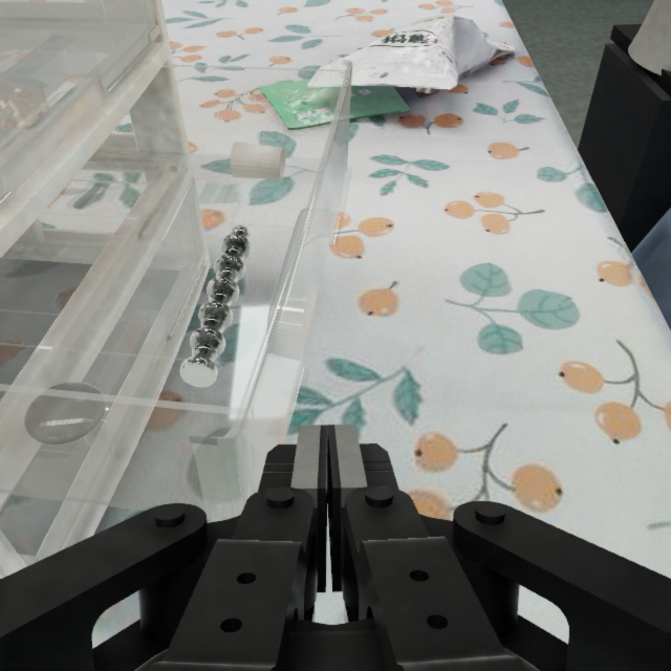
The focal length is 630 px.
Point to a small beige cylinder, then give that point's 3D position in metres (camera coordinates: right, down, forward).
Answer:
[252, 160], at (-0.038, -0.080, 0.289)

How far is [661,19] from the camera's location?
1.819 ft

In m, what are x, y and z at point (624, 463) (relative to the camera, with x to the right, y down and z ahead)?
(0.122, 0.054, 0.267)

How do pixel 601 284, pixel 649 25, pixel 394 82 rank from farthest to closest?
pixel 649 25
pixel 394 82
pixel 601 284

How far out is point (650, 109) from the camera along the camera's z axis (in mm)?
560

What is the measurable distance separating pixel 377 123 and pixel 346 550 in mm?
452

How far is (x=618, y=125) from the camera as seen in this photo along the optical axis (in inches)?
24.48

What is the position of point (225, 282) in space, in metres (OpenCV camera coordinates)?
(-0.039, -0.019, 0.225)

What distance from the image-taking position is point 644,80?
573 mm

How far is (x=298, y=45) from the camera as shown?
644 millimetres

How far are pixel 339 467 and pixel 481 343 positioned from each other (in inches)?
8.23

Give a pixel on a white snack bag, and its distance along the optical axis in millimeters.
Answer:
(390, 58), 503 millimeters

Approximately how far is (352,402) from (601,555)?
7.97 inches

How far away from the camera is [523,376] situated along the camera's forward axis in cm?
30.5

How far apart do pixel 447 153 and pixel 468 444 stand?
0.27 m

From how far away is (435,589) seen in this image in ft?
0.26

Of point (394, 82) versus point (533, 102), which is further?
point (533, 102)

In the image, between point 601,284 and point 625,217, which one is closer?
point 601,284

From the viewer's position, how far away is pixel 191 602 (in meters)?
0.08
